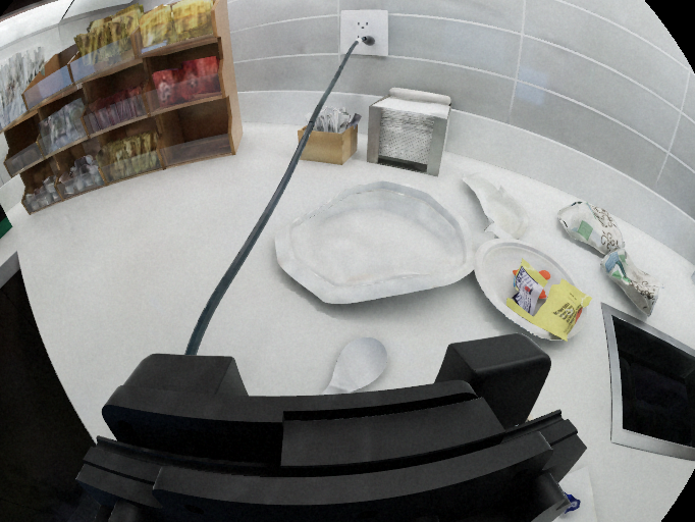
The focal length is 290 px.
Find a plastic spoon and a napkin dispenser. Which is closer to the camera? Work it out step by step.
Plastic spoon: at (363, 359), depth ≈ 22.2 cm
Napkin dispenser: at (413, 132), depth ≈ 43.3 cm
Depths: 22.2 < 43.3
Closer: plastic spoon
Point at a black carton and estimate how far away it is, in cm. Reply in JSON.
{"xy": [8, 227], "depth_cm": 44.4}
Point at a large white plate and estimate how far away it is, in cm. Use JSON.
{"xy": [339, 254], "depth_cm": 30.0}
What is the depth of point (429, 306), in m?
0.261
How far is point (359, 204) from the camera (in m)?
0.373
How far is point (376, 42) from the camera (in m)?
0.485
